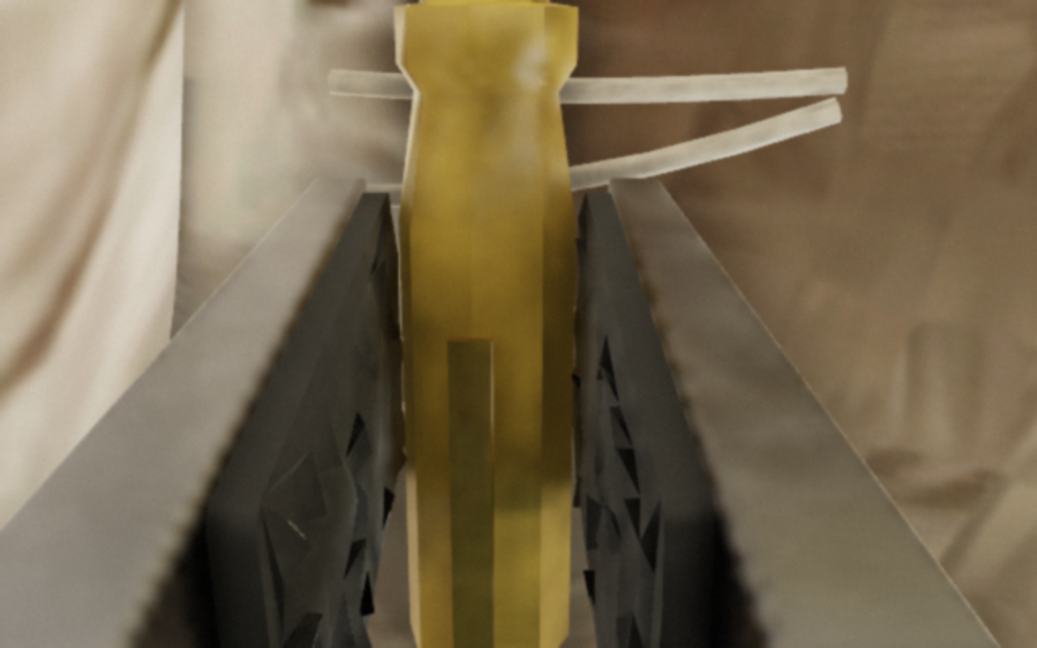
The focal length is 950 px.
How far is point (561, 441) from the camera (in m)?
0.08
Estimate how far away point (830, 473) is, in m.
0.04
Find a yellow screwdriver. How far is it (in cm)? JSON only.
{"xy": [507, 216], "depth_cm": 6.8}
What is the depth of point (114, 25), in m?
0.07
